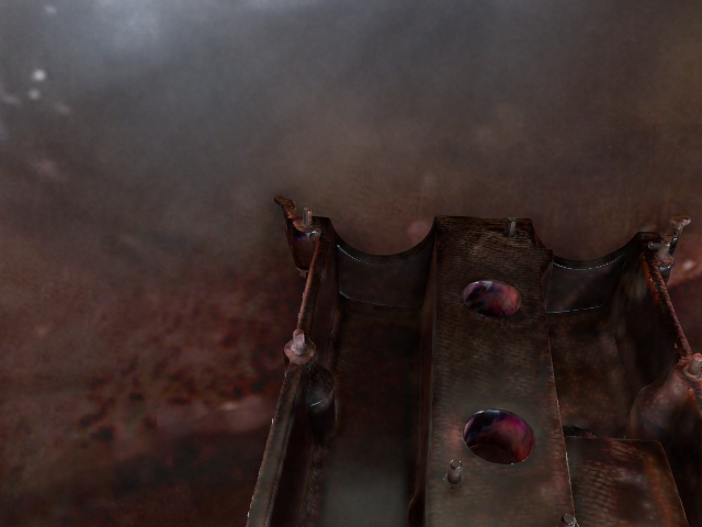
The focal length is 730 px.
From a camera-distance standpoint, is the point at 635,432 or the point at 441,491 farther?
the point at 635,432

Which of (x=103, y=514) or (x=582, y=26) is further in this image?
(x=582, y=26)

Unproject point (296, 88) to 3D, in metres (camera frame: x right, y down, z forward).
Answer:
(-0.033, -0.107, 0.447)

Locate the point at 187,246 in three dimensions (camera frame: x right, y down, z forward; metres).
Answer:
(-0.097, -0.010, 0.433)

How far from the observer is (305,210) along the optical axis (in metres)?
0.41

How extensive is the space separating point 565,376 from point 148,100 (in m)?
0.28

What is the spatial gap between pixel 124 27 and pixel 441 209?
222 millimetres

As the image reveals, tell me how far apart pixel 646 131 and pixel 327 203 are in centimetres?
20.1

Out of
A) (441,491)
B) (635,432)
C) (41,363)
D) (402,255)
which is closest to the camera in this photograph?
(441,491)

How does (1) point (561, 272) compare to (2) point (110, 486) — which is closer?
(2) point (110, 486)

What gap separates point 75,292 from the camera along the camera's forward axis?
1.271 ft

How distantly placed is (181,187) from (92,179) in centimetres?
5.3

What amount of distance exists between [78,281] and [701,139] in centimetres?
36.2

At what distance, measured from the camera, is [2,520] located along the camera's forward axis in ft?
1.07

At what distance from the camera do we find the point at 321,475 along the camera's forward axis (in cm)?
34.5

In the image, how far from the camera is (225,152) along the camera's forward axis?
1.444ft

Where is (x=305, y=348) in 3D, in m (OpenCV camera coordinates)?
(-0.021, 0.040, 0.340)

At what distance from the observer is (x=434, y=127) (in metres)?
0.47

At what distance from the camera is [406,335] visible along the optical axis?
0.43m

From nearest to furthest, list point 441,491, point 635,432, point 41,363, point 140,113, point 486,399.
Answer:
point 441,491, point 486,399, point 635,432, point 41,363, point 140,113

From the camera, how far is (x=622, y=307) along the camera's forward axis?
16.08 inches

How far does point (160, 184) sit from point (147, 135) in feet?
0.10

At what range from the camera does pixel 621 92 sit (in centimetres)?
44.2
